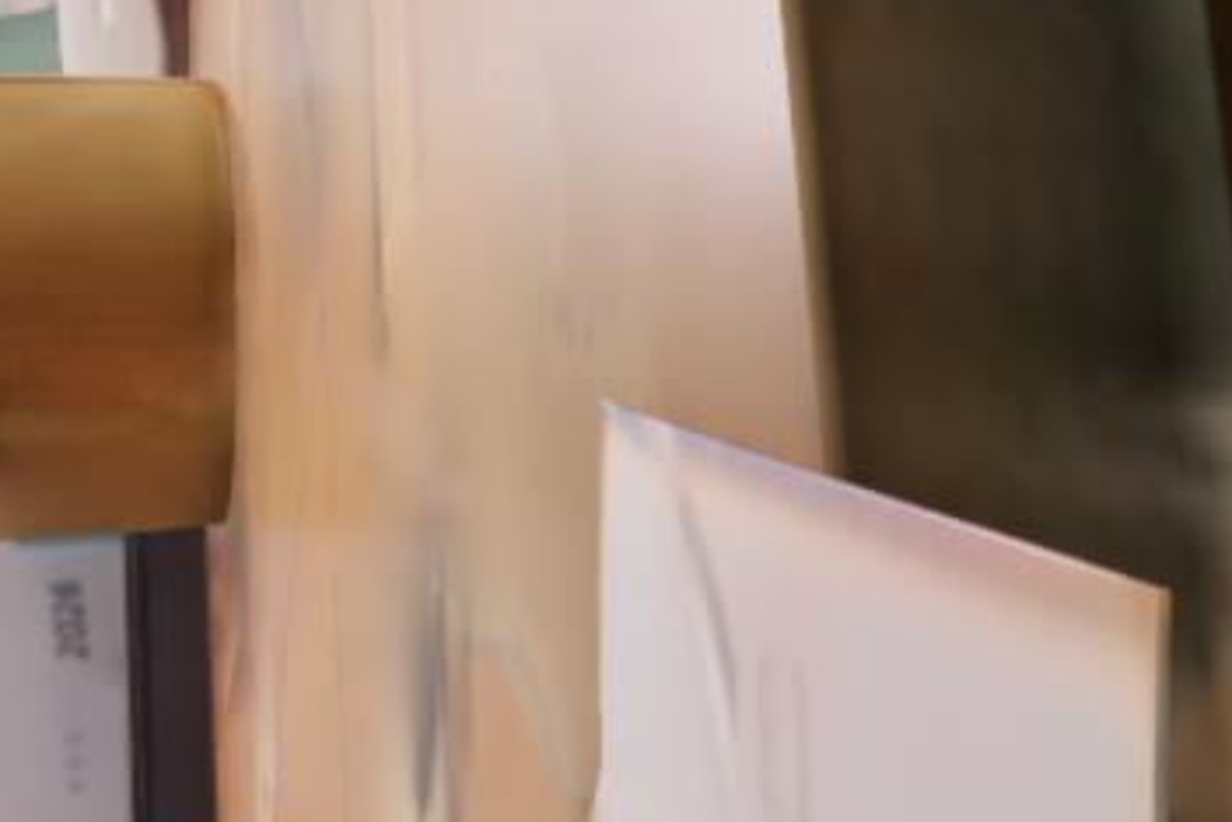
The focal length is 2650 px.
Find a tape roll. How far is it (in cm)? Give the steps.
Position in the image: (78, 362)
Opposite edges: (64, 74), (64, 537)
Span in the image = 537 - 74 = 463 px
True span: about 9.4 cm
Distance = focal length * true span / span in the image = 2650 * 9.4 / 463 = 53.8 cm
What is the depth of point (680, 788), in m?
0.173
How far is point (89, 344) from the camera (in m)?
0.516
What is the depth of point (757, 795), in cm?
15.5
